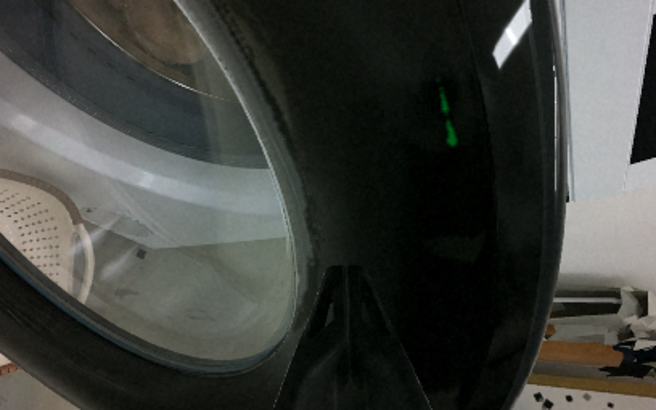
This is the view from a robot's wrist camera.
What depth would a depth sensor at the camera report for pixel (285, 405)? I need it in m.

0.059 m

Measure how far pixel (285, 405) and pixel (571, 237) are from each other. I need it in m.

1.867 m

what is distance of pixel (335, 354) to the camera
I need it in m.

0.070 m

